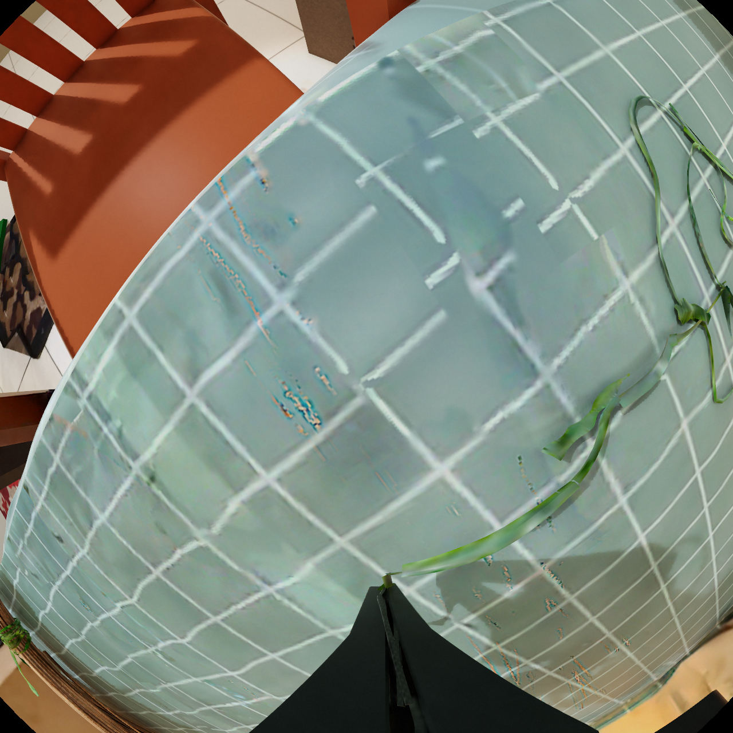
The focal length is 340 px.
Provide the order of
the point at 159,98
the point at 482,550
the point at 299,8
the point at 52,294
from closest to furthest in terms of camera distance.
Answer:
the point at 482,550, the point at 159,98, the point at 52,294, the point at 299,8

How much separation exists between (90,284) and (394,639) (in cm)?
41.7

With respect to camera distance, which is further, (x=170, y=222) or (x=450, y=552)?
(x=170, y=222)

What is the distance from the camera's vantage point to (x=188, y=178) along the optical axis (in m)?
0.267

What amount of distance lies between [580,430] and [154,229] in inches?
14.62

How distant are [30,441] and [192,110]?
0.465m

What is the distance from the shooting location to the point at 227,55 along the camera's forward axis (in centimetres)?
24.0

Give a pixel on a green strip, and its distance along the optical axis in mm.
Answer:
(459,556), 78 mm

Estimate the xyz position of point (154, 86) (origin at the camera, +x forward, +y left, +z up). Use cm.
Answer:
(24.4, 24.7, 32.6)

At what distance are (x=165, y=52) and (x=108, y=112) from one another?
102 millimetres

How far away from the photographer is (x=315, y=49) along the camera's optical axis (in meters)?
0.584

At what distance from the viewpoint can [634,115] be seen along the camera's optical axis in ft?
0.279

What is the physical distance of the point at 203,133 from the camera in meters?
0.258

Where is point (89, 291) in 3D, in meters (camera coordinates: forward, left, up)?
(0.286, 0.311, 0.084)

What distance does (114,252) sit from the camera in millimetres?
279

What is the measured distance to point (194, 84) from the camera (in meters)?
0.246

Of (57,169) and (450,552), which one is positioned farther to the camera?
(57,169)

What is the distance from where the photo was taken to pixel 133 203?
0.270 m
